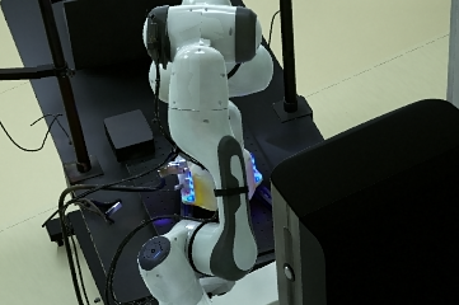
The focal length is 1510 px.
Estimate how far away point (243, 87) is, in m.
3.08
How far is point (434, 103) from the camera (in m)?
2.44
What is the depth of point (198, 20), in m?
2.75
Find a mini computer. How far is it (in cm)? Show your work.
Pixel: (136, 139)
Edge pixels: (109, 141), (150, 129)
Size in pixels = √((150 - 109)² + (141 - 129)²) = 43 px
Real size ≈ 10.1 cm
Distance from the camera = focal length × real size / size in pixels = 1510 × 10.1 / 43 = 354.7 cm
